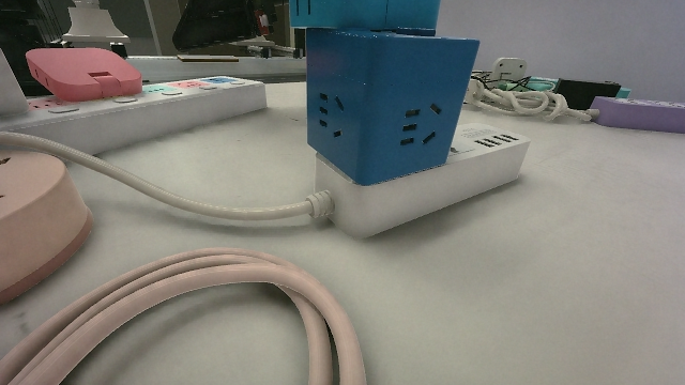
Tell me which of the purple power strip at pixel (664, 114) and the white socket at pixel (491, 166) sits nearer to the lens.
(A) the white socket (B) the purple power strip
(A) the white socket
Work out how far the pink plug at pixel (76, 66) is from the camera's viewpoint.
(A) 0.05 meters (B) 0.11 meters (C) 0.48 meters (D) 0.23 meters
(D) 0.23 meters
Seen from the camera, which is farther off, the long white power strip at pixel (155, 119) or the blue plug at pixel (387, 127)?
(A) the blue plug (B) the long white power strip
(B) the long white power strip
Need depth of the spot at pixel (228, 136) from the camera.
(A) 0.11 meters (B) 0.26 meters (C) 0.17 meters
(B) 0.26 meters
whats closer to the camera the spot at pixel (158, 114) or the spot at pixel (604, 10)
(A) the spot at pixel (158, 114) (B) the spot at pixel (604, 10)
(A) the spot at pixel (158, 114)
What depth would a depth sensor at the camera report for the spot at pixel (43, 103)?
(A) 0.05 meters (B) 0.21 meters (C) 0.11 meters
(B) 0.21 meters
